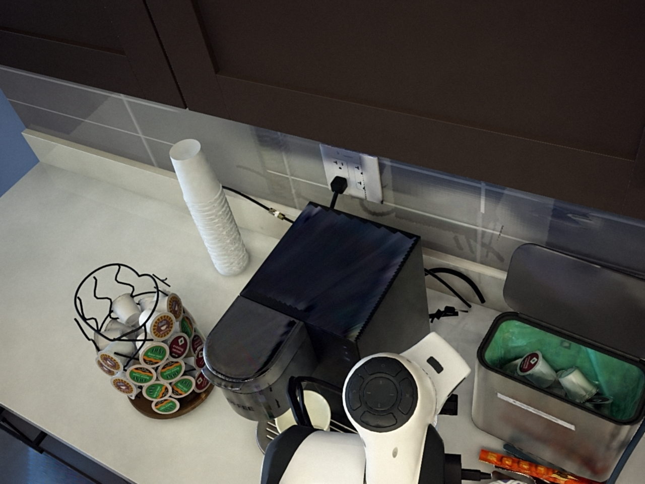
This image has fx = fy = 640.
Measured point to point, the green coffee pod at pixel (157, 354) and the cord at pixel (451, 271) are 54.3 cm apart.
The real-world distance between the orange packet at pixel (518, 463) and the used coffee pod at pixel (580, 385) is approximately 17.4 cm.
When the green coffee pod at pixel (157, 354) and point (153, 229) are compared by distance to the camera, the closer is the green coffee pod at pixel (157, 354).
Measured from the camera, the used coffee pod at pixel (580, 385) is 95.8 cm away.
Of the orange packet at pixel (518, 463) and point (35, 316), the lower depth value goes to the orange packet at pixel (518, 463).
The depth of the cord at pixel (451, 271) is 118.5 cm.
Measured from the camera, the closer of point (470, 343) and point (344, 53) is point (344, 53).
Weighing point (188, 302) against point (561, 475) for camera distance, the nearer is point (561, 475).
